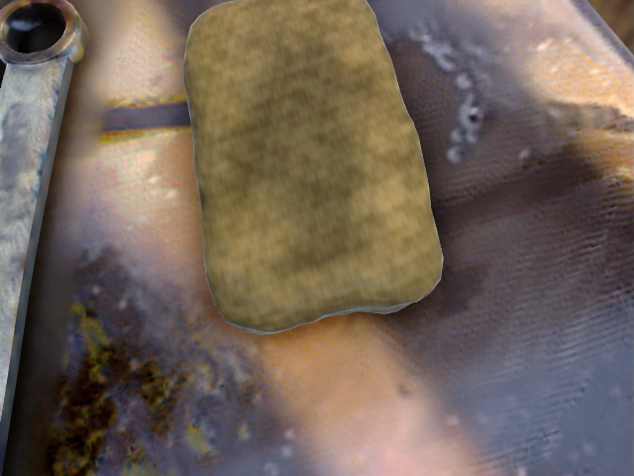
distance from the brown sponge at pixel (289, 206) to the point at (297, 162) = 0.013 metres
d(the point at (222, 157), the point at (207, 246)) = 0.026 metres
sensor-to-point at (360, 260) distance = 0.145 metres
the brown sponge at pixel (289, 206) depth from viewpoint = 0.149 metres
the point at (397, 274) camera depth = 0.144 metres
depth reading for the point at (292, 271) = 0.144 metres
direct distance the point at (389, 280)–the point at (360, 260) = 0.009 metres
